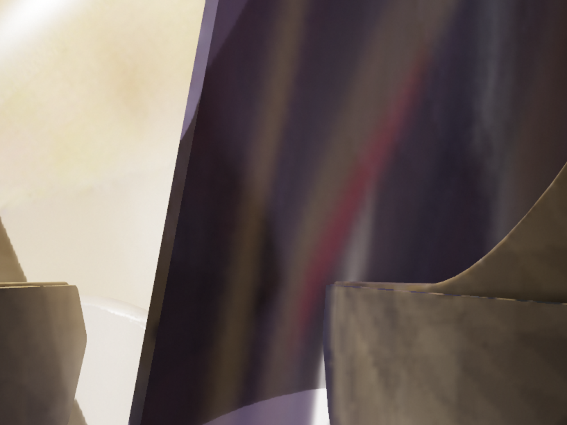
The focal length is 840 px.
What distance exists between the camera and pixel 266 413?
0.482ft

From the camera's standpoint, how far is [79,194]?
188 millimetres

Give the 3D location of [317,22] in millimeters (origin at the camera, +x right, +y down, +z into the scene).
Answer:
(6, -32, 141)

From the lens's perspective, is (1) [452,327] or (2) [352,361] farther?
(2) [352,361]

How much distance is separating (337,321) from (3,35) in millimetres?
118

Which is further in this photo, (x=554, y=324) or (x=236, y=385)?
(x=236, y=385)

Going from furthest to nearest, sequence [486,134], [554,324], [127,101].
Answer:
[127,101], [486,134], [554,324]

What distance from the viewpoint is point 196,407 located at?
0.14m

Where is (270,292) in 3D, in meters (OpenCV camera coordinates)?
(-0.002, 0.014, 0.144)

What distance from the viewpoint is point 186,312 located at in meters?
0.13

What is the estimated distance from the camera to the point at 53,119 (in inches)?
7.33

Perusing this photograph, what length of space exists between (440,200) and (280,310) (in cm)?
3.4

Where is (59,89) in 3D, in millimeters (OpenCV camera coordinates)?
(-49, -27, 185)

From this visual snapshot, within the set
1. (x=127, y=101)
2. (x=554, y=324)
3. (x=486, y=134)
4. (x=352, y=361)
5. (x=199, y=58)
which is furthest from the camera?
(x=127, y=101)

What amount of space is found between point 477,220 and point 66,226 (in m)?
0.09

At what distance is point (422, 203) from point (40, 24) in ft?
0.30

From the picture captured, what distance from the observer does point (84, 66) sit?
18.2cm

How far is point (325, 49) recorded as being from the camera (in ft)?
0.47

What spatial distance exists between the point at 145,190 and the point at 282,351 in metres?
0.06

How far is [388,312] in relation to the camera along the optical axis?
0.07 metres

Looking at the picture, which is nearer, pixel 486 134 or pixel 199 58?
pixel 199 58

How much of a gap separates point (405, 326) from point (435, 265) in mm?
88

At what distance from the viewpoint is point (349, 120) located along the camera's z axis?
14.6 centimetres
